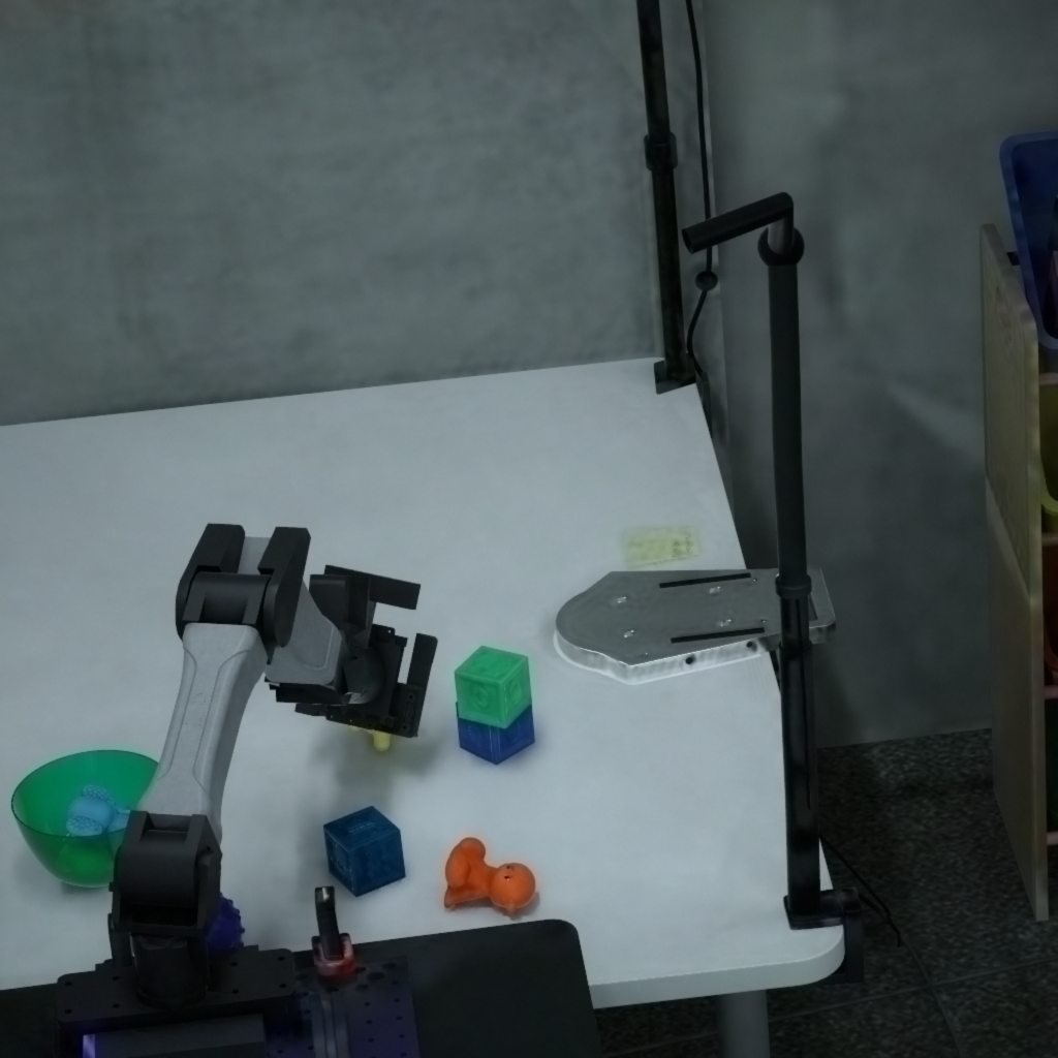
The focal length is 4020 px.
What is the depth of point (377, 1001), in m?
3.40
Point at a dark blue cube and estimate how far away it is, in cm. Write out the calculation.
Location: (376, 858)
Edges: (349, 814), (379, 888)
Apparent span = √((379 − 349)² + (888 − 814)²) = 80 px
Physical span ≈ 7.5 cm
Distance = focal length × physical span ÷ apparent span = 4020 × 7.5 ÷ 80 = 376.9 cm
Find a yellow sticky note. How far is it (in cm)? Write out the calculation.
Location: (634, 543)
Edges: (625, 548), (697, 542)
Apparent span = √((697 − 625)² + (548 − 542)²) = 72 px
Physical span ≈ 7.7 cm
Distance = focal length × physical span ÷ apparent span = 4020 × 7.7 ÷ 72 = 429.9 cm
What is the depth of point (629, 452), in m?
4.47
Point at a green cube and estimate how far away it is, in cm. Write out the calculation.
Location: (484, 694)
Edges: (484, 723), (501, 649)
Apparent span = √((501 − 484)² + (723 − 649)²) = 76 px
Physical span ≈ 7.4 cm
Distance = focal length × physical span ÷ apparent span = 4020 × 7.4 ÷ 76 = 391.4 cm
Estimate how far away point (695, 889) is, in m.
3.71
